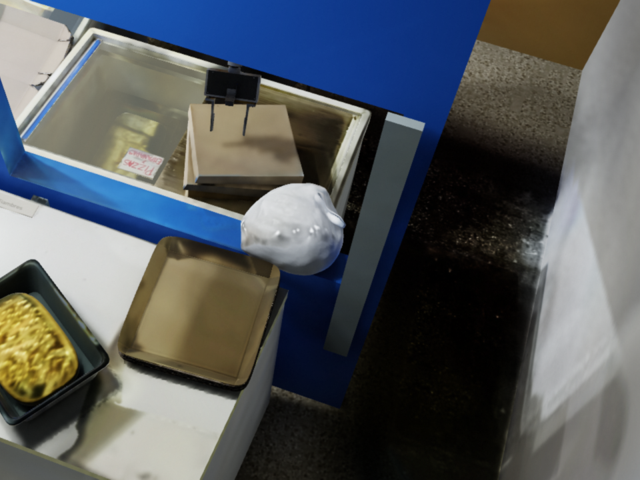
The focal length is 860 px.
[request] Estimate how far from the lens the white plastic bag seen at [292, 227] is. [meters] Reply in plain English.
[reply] Depth: 2.38m.
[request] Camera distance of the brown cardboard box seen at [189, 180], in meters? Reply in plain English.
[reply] I'd say 2.57m.
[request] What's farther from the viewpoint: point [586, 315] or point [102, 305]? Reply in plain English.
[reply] Point [586, 315] lies farther out.
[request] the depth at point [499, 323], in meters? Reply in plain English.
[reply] The depth is 3.56m.
